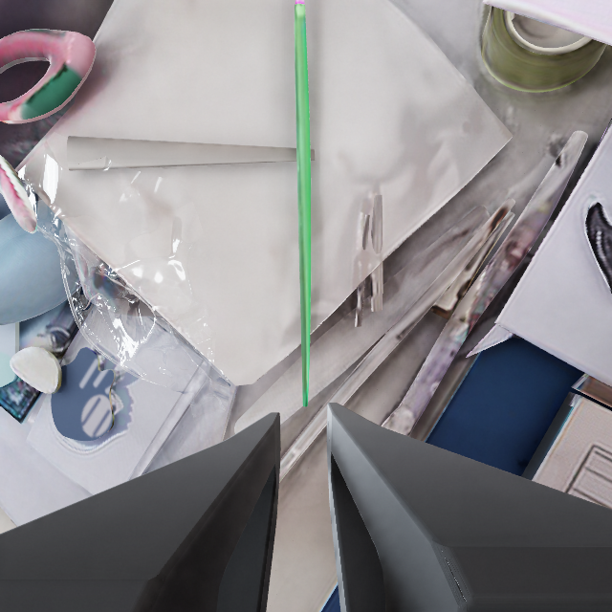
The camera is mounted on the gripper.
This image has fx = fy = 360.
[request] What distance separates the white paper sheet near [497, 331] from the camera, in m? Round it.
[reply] 0.13 meters
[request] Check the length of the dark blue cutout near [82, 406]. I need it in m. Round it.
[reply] 0.04 meters
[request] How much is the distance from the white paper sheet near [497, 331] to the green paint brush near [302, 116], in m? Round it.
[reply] 0.10 meters
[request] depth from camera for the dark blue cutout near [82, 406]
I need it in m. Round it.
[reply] 0.15 meters
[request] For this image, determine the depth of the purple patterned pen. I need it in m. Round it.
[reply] 0.13 meters
